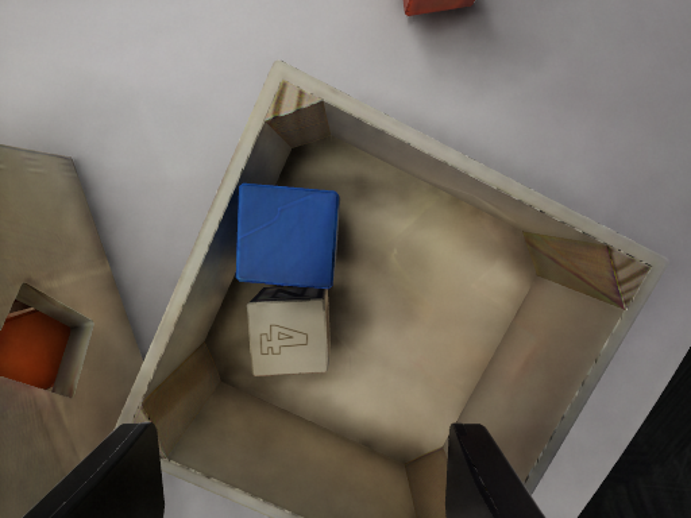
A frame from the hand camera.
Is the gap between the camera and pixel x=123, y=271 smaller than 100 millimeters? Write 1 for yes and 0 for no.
0
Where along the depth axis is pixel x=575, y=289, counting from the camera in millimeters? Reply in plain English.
Pixel x=575, y=289 has a depth from the camera of 149 millimeters.
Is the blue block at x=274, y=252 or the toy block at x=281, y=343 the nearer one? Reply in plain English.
Of the blue block at x=274, y=252 and the toy block at x=281, y=343, the camera is closer to the blue block.
